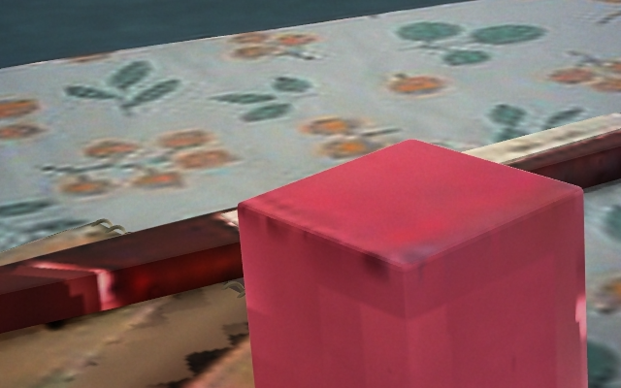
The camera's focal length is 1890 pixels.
Give me the range from the camera to the dark red long bar near x=90, y=283. Use cm. Digits only. 63.2
How far away does the spot at x=84, y=356 sit from the point where this was shot? Use cm. Digits only. 61.1
Which one's further back, the spot at x=608, y=131 or the spot at x=449, y=318? spot at x=608, y=131
distance from camera to the spot at x=314, y=267? Use cm. Digits only. 52.0
